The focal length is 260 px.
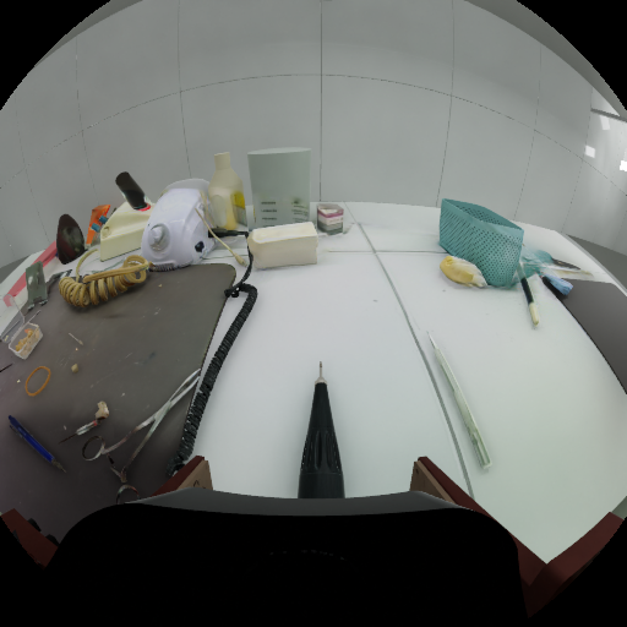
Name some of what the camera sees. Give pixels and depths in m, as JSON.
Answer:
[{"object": "grey cylinder", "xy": [284, 201], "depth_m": 0.347}, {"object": "beige coiled cord", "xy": [71, 284], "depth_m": 0.254}, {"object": "teal plastic basket", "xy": [496, 261], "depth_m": 0.294}, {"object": "plastic bottle", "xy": [228, 192], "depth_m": 0.339}, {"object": "black coiled cord", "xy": [230, 333], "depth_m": 0.228}]

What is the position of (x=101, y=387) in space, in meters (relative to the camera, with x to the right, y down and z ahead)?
(-0.204, 0.071, 0.181)

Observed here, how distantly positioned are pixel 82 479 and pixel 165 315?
7.65 inches

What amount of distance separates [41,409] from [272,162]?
41.7cm

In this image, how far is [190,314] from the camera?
10.17 inches

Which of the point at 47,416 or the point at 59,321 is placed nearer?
the point at 47,416

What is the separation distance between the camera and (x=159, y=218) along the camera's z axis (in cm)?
31.6

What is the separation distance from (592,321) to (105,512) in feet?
1.740

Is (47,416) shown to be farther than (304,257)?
No

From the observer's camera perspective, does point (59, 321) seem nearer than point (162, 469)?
No

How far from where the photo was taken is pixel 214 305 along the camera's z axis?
269 mm

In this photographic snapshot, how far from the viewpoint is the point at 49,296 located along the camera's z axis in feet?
0.964

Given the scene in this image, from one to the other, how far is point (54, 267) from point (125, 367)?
0.517m

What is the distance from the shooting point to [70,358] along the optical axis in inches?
7.94

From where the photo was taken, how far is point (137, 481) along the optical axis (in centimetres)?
12.6

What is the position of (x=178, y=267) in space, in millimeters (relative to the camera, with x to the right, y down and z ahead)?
(-191, -65, 325)

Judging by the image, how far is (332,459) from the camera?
5.22 inches

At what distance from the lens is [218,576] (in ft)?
0.046
